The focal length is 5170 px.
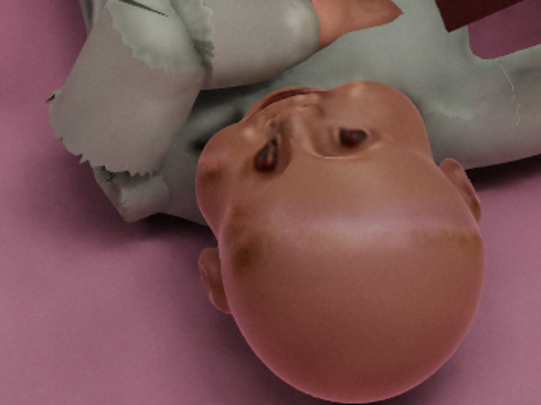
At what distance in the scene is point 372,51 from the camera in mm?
2253

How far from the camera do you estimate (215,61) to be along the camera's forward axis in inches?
86.97

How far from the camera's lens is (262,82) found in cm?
224.4

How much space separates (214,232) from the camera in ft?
7.24

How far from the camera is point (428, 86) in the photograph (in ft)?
7.38

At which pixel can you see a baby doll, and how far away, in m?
[201,73], 2.212 m

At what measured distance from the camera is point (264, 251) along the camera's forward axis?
2146mm

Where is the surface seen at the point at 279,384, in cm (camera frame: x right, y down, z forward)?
(0.4, 7.9, 223.2)

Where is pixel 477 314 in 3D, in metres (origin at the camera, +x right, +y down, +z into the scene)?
(0.090, 0.049, 2.254)

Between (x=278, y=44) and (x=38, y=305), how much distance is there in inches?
6.19

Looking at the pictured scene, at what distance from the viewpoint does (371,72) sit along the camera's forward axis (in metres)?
2.25

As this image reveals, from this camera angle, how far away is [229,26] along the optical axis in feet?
7.25
